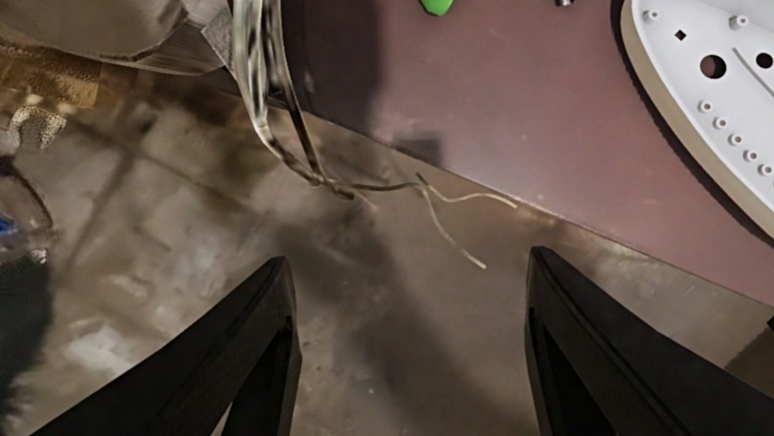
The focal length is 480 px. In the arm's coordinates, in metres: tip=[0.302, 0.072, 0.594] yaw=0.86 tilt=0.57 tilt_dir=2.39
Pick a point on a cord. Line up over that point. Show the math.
Cord: at (286, 158)
Where the gripper would land: (399, 189)
Error right in the picture ~ -0.057 m
Error up in the picture ~ 0.033 m
Picture right, in the arm's axes = (cos(yaw), sin(yaw)) = (cos(0.86), sin(0.86)) = (0.652, 0.758)
Picture up, in the arm's axes = (-sin(yaw), cos(yaw)) = (-0.758, 0.652)
Move = error right * picture right + error up * picture up = -0.057 * (0.652, 0.758) + 0.033 * (-0.758, 0.652) = (-0.062, -0.022) m
Target = tip + move = (0.302, 0.072) + (-0.062, -0.022) = (0.240, 0.050) m
Length of the move = sqrt((-0.062)**2 + (-0.022)**2) = 0.066 m
Lined up to begin with (within 0.02 m)? 0.066 >= 0.02, so no
